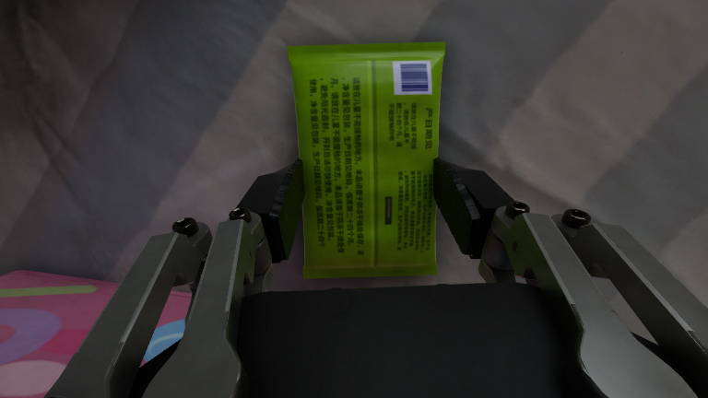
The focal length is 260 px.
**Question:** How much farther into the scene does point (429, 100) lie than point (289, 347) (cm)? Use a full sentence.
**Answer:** From the viewpoint, point (429, 100) is farther than point (289, 347) by approximately 7 centimeters.

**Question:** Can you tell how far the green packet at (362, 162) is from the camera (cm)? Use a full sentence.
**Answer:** The green packet at (362, 162) has a depth from the camera of 11 centimeters.

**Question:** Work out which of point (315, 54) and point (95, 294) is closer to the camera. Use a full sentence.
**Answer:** Measured from the camera, the closer of point (315, 54) and point (95, 294) is point (315, 54).

